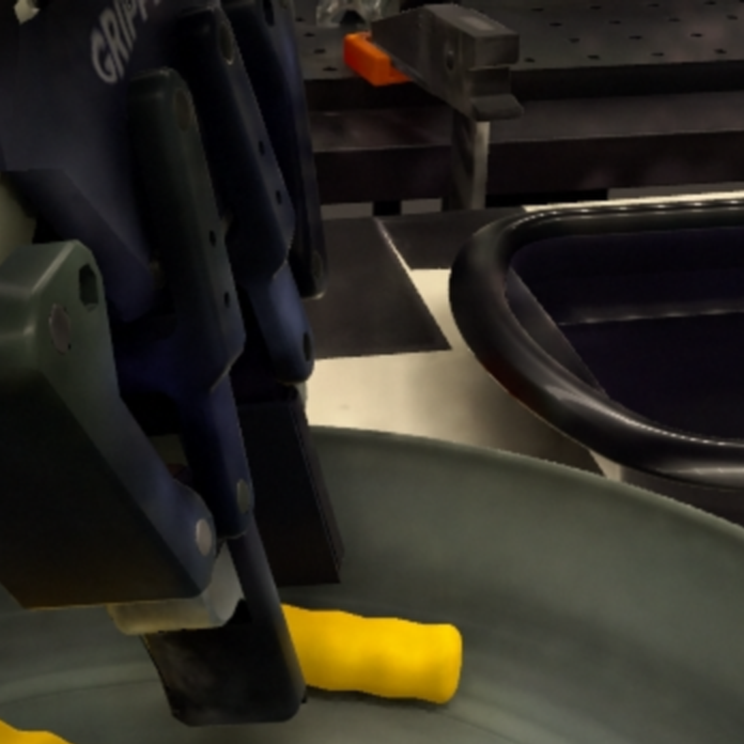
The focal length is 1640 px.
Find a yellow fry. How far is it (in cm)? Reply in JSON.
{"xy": [422, 657], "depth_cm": 27.8}
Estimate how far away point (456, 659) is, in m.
0.279
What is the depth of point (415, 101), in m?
0.606
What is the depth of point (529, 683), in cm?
28.9
